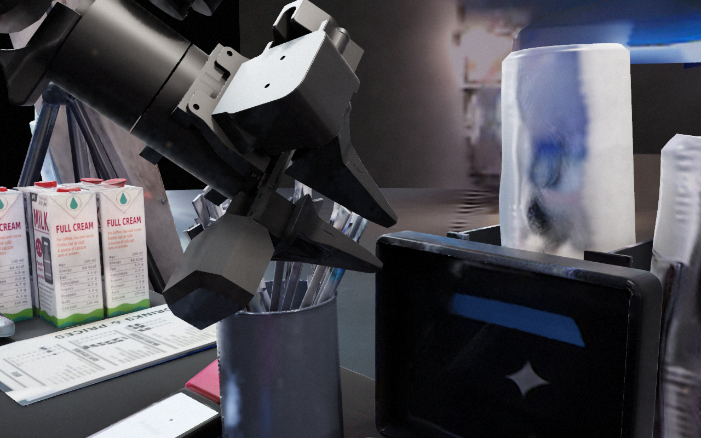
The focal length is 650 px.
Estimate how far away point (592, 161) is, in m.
0.41
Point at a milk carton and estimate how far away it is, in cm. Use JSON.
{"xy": [63, 238], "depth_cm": 93.0}
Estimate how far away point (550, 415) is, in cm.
40.2
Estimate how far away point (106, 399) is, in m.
0.70
